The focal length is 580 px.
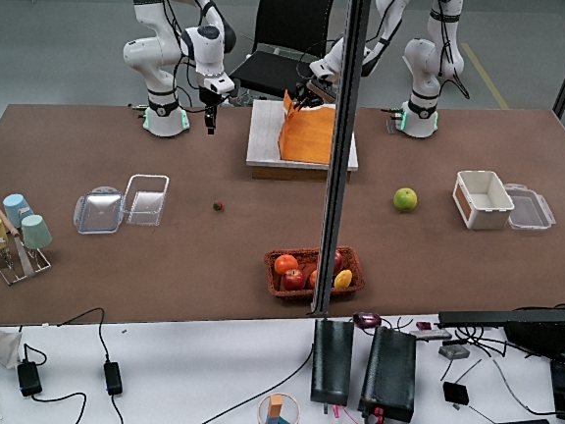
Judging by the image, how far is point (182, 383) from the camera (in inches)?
60.62

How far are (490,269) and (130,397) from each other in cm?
119.3

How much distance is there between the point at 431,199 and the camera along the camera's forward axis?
2.171 metres

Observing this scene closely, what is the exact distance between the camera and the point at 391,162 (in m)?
2.344

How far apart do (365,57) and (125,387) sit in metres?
1.389

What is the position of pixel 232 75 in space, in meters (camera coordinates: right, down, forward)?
(-0.286, -0.794, 3.368)

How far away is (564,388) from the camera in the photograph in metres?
1.549

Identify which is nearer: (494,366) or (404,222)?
(494,366)

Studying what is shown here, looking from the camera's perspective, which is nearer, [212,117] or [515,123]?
[212,117]

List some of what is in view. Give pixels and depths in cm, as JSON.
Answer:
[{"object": "clear plastic lid", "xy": [95, 214], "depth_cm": 202.0}, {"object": "white plastic box", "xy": [474, 190], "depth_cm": 219.4}, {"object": "clear plastic box", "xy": [148, 209], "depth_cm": 205.1}, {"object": "flat black slab", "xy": [537, 335], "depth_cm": 165.9}, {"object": "power brick", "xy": [113, 370], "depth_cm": 152.6}, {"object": "power supply", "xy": [338, 354], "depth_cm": 155.6}]

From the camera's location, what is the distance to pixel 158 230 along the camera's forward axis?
1.978 meters

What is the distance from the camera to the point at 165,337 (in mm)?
1649

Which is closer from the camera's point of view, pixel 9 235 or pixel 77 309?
pixel 77 309

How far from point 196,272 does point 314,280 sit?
0.378m

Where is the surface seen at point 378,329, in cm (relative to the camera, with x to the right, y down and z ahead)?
(27.1, 33.2, 162.5)

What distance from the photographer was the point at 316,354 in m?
1.553

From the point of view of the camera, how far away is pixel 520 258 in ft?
6.395

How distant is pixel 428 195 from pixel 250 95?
2.179 m
